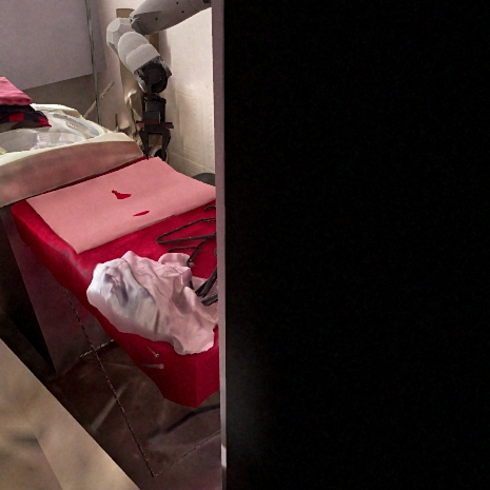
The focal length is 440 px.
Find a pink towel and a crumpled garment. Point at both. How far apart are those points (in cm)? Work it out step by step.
Pink towel: at (96, 208), depth ≈ 135.5 cm
Crumpled garment: at (147, 289), depth ≈ 97.4 cm
Gap in the image plane ≈ 33.7 cm
Depth gap = 135.5 − 97.4 = 38.1 cm
Straight-line distance = √(gap in the image plane² + depth gap²) = √(33.7² + 38.1²) = 50.9 cm
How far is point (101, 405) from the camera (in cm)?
179.3
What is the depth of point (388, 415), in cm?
50.8
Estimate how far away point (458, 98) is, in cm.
30.2
